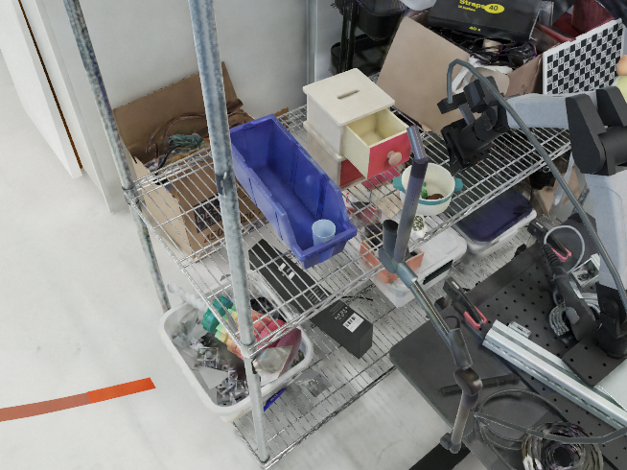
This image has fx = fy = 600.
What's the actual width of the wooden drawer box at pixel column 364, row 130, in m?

About 0.18 metres

